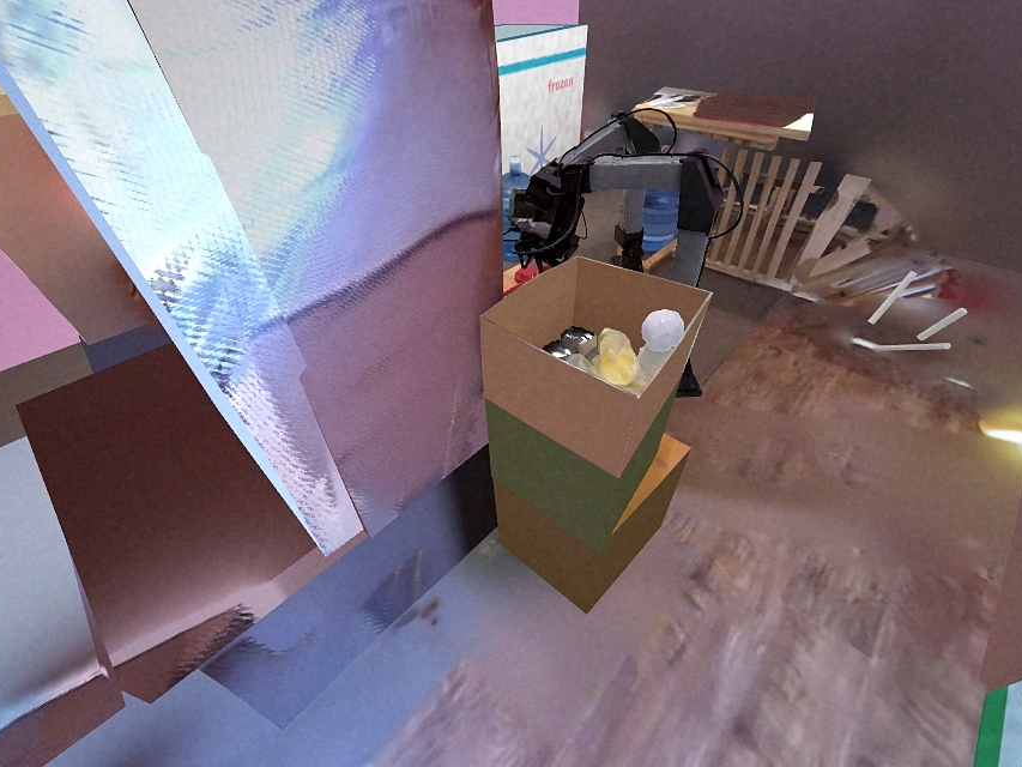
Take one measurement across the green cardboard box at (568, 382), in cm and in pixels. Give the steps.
Physical size: about 48.4 cm
Endpoints: (527, 501), (610, 264)
Size in the image = sqrt((610 - 527)^2 + (501 - 264)^2) = 251 px
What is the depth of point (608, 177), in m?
0.875
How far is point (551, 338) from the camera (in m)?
0.895
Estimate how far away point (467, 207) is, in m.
0.596
